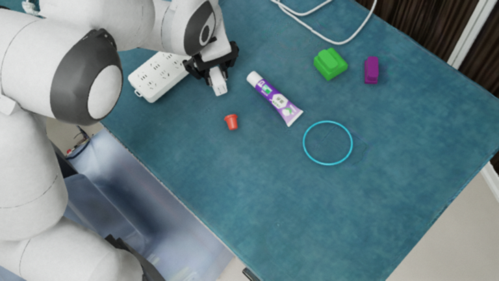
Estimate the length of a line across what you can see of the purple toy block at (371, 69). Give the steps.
Actual size ≈ 6.8 cm
Edges: (371, 56), (371, 83)
Apparent size = 83 - 56 = 27 px
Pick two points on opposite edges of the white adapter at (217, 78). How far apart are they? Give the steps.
Actual size ≈ 6.8 cm
Edges: (214, 67), (221, 94)
Apparent size = √((221 - 214)² + (94 - 67)²) = 28 px
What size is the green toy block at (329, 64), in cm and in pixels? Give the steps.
Actual size ≈ 7.6 cm
Edges: (319, 52), (338, 74)
Apparent size = √((338 - 319)² + (74 - 52)²) = 29 px
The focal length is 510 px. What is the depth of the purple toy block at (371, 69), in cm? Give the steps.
Distance = focal length · actual size / apparent size = 510 · 6.8 / 27 = 128.4 cm
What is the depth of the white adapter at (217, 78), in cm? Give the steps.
Distance = focal length · actual size / apparent size = 510 · 6.8 / 28 = 123.9 cm
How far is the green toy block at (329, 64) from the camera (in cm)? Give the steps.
Distance = focal length · actual size / apparent size = 510 · 7.6 / 29 = 133.7 cm
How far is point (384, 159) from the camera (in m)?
1.196
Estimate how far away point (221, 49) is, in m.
1.041
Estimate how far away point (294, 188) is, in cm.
118.0
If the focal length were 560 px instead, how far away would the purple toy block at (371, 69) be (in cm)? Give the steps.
Distance = focal length · actual size / apparent size = 560 · 6.8 / 27 = 141.0 cm
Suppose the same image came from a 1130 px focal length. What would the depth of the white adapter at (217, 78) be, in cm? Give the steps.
Distance = focal length · actual size / apparent size = 1130 · 6.8 / 28 = 274.4 cm
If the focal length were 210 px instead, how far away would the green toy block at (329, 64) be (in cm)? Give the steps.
Distance = focal length · actual size / apparent size = 210 · 7.6 / 29 = 55.0 cm
